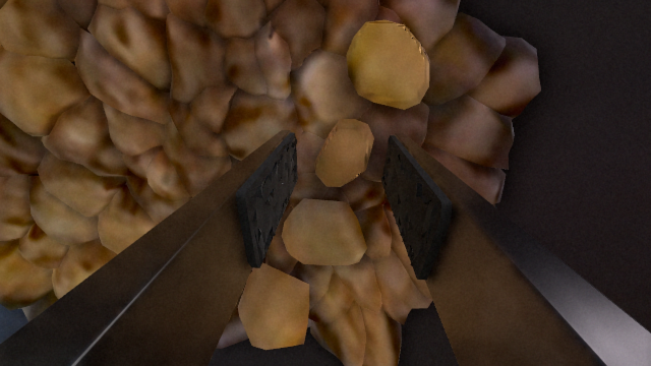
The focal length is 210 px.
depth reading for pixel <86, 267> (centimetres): 12.1
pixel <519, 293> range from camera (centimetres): 2.5
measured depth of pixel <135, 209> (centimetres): 12.2
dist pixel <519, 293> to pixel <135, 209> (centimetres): 16.5
